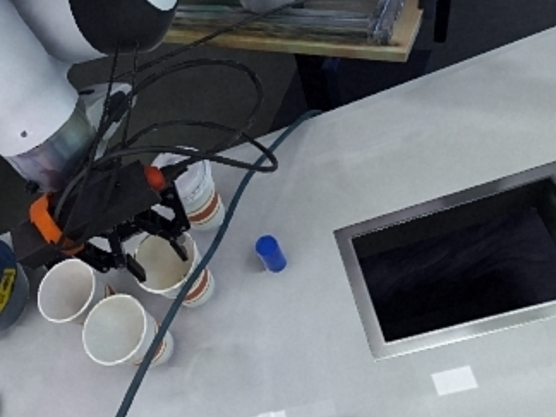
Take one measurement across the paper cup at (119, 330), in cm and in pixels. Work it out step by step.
Real size ≈ 8.8 cm
Opposite edges: (103, 363), (135, 298)
Apparent size = √((135 - 103)² + (363 - 298)²) = 72 px
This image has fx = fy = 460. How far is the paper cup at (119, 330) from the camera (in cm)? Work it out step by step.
Distance from the camera = focal length · real size / apparent size = 460 · 8.8 / 72 = 56.2 cm
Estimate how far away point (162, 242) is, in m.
0.613
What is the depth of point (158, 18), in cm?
35.2
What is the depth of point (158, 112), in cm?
208.7
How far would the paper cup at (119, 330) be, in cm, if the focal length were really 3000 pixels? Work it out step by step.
Distance from the camera = focal length · real size / apparent size = 3000 · 8.8 / 72 = 366.7 cm
